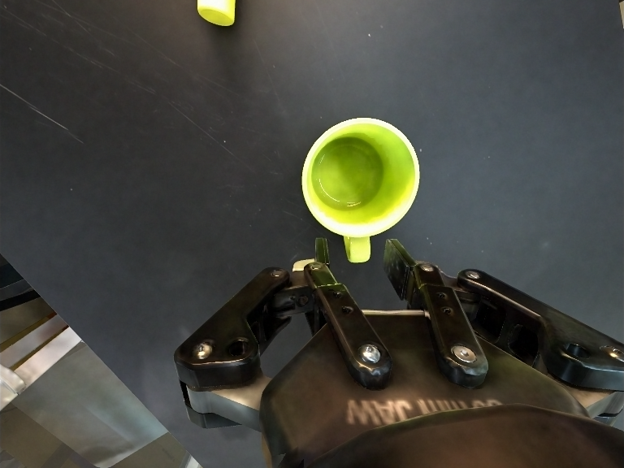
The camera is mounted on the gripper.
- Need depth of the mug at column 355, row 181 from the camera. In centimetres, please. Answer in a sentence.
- The mug at column 355, row 181 is at a depth of 27.3cm.
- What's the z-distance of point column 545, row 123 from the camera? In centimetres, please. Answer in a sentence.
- The camera sees point column 545, row 123 at a depth of 26.7cm.
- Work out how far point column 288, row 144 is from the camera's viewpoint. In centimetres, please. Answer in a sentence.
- The camera sees point column 288, row 144 at a depth of 27.2cm.
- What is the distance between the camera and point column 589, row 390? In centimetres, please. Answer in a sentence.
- The distance from the camera to point column 589, row 390 is 7.4cm.
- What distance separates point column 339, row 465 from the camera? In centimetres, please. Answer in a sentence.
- In this image, the depth of point column 339, row 465 is roughly 3.7cm.
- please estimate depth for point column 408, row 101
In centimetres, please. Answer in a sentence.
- The camera is separated from point column 408, row 101 by 26.1cm.
